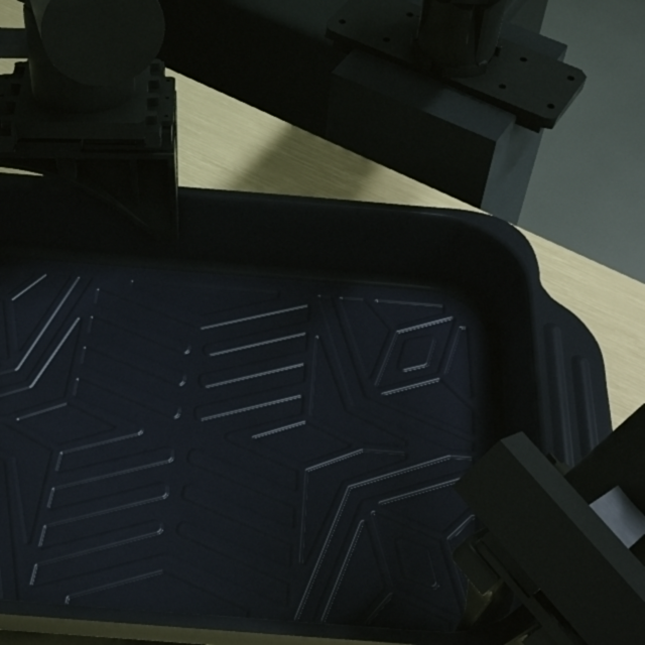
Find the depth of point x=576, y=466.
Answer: 476 mm
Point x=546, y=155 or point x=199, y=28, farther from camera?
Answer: Point x=546, y=155
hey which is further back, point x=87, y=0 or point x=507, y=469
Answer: Point x=87, y=0
